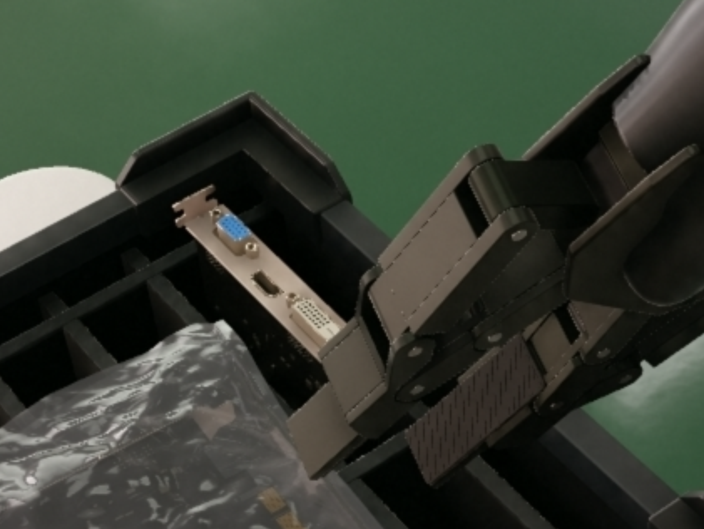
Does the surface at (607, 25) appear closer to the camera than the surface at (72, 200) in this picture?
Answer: no
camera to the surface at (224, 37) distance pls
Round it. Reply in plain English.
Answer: It's about 2.3 m away.
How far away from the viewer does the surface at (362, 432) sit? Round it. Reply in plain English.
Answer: Around 0.6 m.
